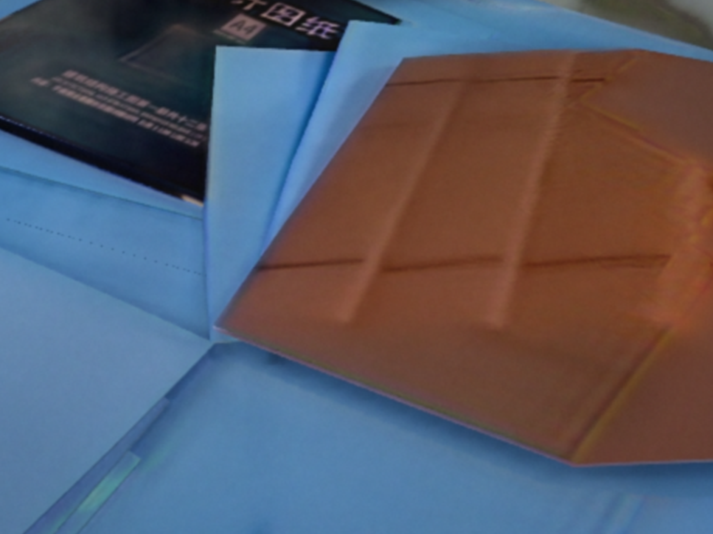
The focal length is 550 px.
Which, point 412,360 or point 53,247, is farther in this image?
point 53,247

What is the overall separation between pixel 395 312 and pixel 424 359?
3.2 centimetres

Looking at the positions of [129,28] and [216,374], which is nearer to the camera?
[216,374]

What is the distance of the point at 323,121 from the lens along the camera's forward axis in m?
0.409

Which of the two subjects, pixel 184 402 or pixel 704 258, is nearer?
pixel 184 402

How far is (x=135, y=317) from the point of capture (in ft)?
1.022

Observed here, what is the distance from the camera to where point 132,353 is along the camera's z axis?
0.299 metres

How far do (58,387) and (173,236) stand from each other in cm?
10.7

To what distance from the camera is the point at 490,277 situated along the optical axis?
318 millimetres

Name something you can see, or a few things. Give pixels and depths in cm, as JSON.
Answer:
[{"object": "flat brown cardboard sheet", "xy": [639, 315], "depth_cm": 30.6}, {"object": "loose blue sheet", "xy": [78, 218], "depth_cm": 35.7}, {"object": "light blue sheet", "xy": [258, 107], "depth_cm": 42.0}, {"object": "black rectangular stationery", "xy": [78, 47], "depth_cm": 45.5}]

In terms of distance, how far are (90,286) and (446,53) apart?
34.5cm

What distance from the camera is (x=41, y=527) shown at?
25.3cm

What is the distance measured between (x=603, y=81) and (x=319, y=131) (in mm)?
270

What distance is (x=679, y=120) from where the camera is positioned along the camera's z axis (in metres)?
0.446

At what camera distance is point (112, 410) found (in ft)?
0.924

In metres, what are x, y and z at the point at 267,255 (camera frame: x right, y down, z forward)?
(-0.048, -0.006, 0.320)

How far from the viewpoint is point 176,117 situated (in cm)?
41.0

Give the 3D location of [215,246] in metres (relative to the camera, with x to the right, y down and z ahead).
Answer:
(-0.080, -0.012, 0.331)
